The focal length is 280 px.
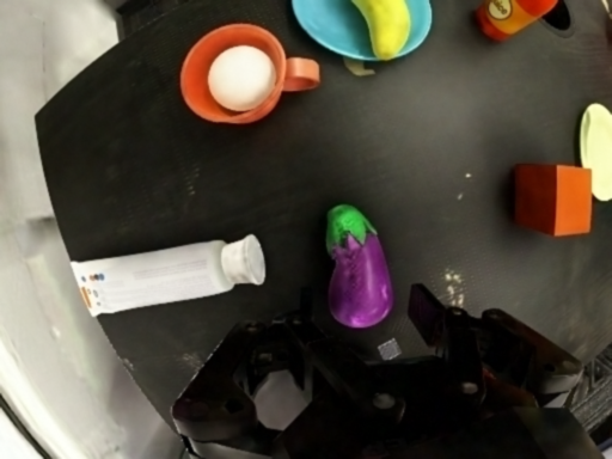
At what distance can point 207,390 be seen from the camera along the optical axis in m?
0.070

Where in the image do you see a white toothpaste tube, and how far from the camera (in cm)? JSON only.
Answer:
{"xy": [202, 277], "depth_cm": 15.9}

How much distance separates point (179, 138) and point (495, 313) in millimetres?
215

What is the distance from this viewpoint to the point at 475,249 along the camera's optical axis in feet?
0.609

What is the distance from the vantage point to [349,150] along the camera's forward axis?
0.176 metres

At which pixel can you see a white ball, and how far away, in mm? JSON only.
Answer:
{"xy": [245, 85], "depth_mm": 132}

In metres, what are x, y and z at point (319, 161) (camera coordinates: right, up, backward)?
(0.009, 0.043, -0.178)

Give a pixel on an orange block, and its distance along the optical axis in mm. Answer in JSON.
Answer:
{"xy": [565, 197], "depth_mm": 129}

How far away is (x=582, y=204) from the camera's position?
0.129 meters

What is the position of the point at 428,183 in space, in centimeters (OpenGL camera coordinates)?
(8.3, 3.1, -17.8)

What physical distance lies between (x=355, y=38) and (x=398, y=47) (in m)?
0.034

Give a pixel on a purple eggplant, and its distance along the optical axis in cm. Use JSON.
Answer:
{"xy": [355, 239], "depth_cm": 15.6}

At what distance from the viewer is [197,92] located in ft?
0.471

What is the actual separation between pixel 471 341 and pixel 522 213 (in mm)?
143

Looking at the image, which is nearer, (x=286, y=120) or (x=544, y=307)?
(x=286, y=120)

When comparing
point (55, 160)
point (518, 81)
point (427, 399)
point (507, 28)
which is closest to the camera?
point (427, 399)

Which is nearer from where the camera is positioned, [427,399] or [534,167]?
[427,399]

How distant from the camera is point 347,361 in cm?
8.0

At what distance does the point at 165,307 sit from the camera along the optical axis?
0.200m

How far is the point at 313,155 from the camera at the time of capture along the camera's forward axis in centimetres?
17.7

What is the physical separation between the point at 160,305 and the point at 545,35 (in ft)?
1.365
